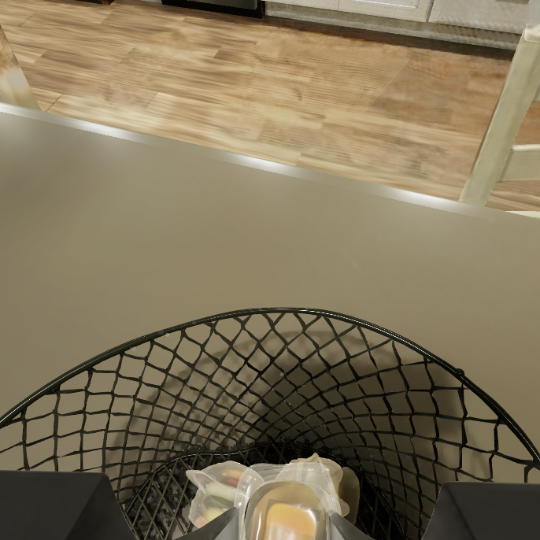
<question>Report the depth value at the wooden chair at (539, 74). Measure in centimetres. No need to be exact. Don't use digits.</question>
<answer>Thirty-six centimetres.</answer>
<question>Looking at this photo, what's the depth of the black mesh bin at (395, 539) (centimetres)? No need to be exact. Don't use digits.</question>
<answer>Twenty centimetres.</answer>
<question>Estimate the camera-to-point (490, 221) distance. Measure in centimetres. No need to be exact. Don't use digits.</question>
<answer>Thirty centimetres.</answer>
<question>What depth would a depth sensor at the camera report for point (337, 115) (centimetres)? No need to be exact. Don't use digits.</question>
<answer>One hundred seventy-five centimetres.</answer>
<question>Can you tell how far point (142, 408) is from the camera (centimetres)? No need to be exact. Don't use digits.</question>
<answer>Twenty-four centimetres.</answer>
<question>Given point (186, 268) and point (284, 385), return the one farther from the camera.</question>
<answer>Point (186, 268).</answer>
